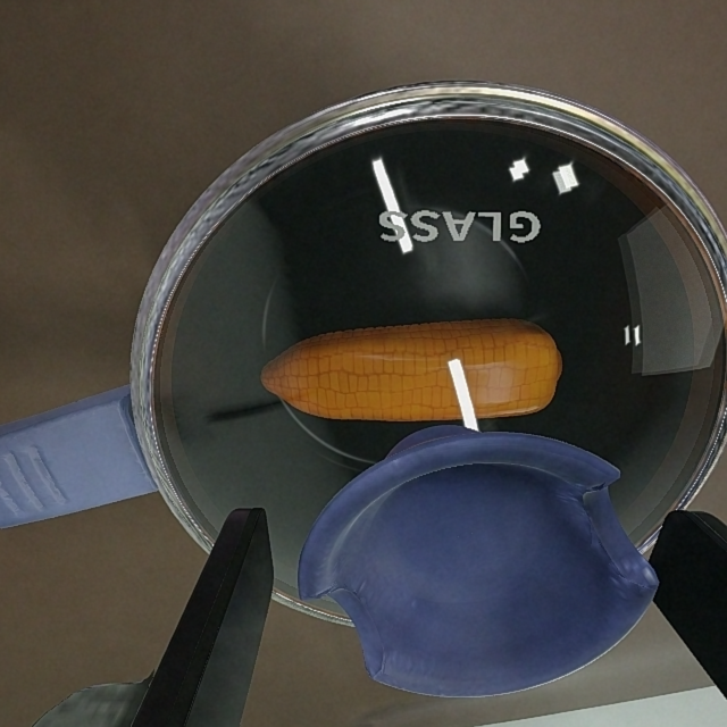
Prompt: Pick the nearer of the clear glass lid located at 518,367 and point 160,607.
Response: clear glass lid located at 518,367

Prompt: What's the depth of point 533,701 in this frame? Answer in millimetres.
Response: 299

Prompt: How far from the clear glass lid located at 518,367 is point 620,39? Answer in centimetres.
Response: 15.6

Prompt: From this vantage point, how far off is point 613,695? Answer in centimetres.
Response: 29.6

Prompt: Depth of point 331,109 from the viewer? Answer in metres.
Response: 0.075

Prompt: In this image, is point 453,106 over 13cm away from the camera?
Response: no

